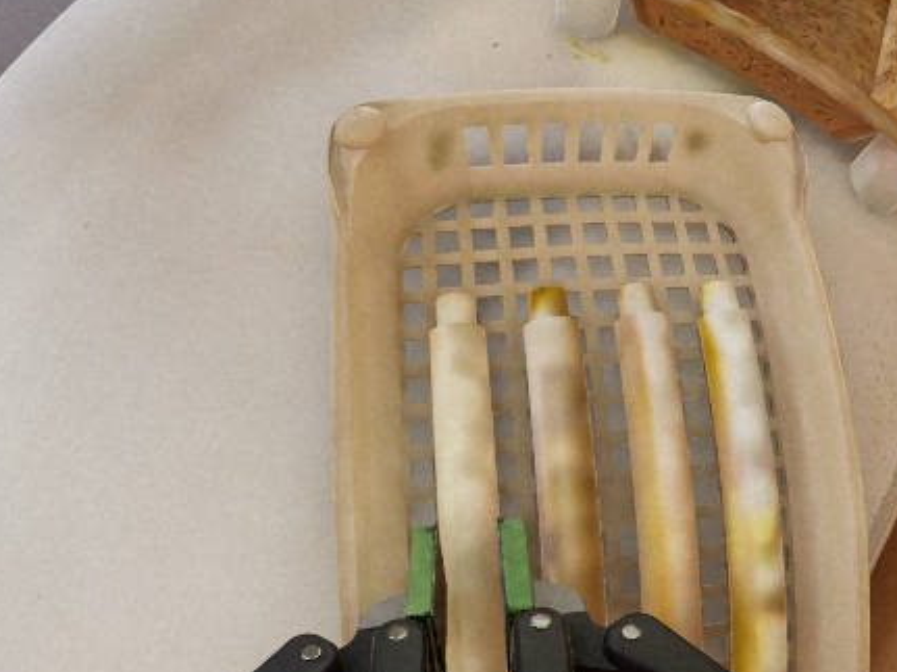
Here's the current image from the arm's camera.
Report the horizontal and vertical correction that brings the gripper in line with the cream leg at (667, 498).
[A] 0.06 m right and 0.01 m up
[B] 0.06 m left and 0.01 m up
A

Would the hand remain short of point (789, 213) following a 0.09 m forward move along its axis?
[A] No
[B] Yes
A

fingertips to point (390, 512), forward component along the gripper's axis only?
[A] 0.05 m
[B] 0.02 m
B

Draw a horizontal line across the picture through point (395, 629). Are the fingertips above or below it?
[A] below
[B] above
B

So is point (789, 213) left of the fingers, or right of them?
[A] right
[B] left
A

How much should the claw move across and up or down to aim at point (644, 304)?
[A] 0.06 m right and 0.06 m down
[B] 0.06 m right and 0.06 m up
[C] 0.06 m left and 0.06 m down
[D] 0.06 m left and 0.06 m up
B

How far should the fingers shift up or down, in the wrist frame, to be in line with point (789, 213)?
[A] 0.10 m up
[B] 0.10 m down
A

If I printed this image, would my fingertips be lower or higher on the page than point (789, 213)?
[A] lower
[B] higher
A

